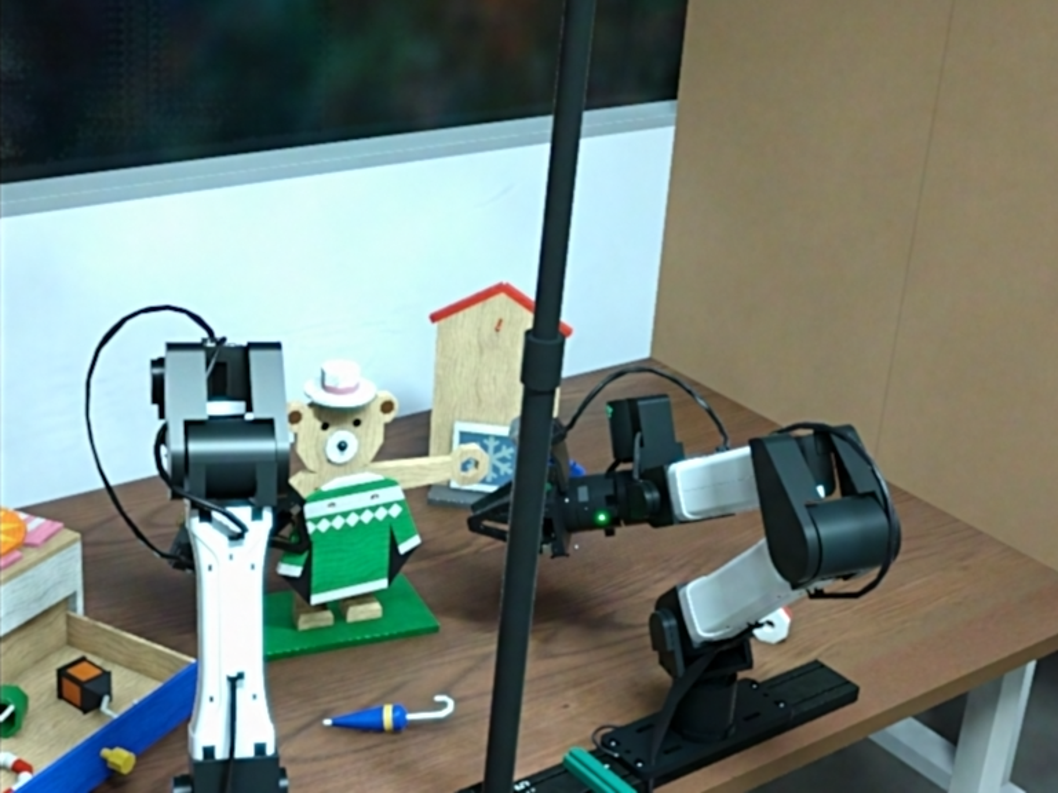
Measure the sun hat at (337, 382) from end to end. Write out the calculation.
Real size ~ 6.7 cm
Edges: (305, 382), (371, 382)
Apparent size = 371 - 305 = 66 px
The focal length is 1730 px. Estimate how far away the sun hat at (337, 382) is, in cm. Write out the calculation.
Depth = focal length * real size / apparent size = 1730 * 6.7 / 66 = 175.6 cm
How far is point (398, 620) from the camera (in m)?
1.84
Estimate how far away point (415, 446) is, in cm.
226.2
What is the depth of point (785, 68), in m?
2.27
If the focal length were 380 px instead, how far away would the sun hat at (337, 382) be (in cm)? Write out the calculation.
Depth = focal length * real size / apparent size = 380 * 6.7 / 66 = 38.6 cm
